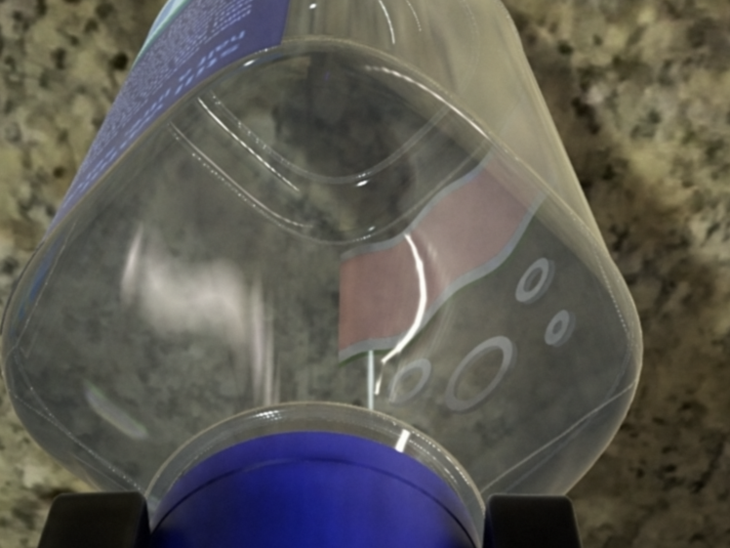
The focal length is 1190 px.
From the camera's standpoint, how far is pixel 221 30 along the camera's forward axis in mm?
141

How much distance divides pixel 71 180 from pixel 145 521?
23.8 centimetres

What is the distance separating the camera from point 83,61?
1.008 ft

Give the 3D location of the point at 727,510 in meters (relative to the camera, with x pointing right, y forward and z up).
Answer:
(0.115, 0.376, -0.075)

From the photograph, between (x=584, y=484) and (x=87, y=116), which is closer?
(x=87, y=116)

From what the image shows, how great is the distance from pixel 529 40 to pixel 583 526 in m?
0.160

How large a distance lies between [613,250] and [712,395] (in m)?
0.059

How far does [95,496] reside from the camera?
95 millimetres

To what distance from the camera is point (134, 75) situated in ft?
0.589

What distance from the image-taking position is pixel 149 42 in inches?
7.75

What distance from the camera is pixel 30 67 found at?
1.011 ft

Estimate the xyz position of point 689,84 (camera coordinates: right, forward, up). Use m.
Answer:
(0.084, 0.311, 0.049)

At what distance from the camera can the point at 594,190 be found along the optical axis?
32.5 cm

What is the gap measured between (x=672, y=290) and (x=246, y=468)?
26.2 cm

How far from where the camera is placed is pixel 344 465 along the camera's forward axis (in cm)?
9.5

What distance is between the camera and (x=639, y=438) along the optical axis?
0.363 m

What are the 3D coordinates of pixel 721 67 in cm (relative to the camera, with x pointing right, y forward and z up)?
(9.2, 30.9, 5.3)

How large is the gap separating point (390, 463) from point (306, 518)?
0.011 m
